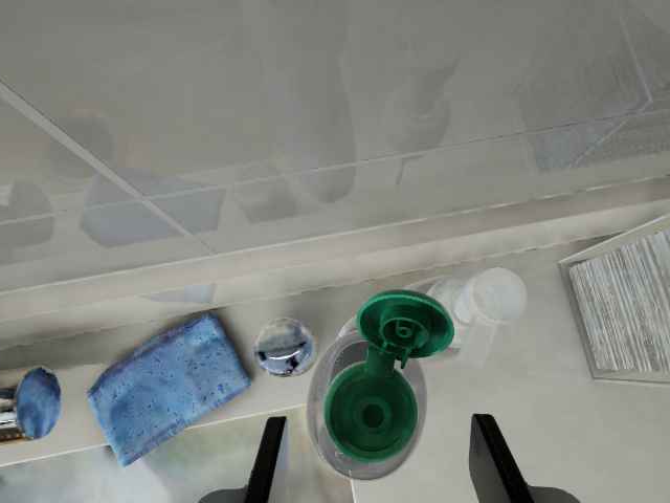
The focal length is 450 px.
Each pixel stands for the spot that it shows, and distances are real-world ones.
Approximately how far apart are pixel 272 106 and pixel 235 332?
267mm

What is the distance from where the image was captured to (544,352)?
359mm

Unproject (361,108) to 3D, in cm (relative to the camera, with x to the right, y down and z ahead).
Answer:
(0.9, -4.6, 14.3)

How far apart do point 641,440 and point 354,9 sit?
39.2cm

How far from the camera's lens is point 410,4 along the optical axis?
10.3 centimetres

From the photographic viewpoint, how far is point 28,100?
4.48 inches

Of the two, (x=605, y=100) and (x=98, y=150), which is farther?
(x=605, y=100)

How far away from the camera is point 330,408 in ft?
0.48

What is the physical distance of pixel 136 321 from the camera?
1.194 ft

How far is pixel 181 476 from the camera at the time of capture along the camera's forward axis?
1.645 ft

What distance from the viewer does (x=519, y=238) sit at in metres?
0.32

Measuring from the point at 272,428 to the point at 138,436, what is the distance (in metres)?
0.25

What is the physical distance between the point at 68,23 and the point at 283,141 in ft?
0.24

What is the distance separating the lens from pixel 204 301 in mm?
334

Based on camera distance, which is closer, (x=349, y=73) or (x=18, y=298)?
(x=349, y=73)

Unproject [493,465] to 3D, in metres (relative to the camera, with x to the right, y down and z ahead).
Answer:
(0.043, 0.057, 0.118)

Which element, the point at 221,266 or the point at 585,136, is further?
the point at 221,266
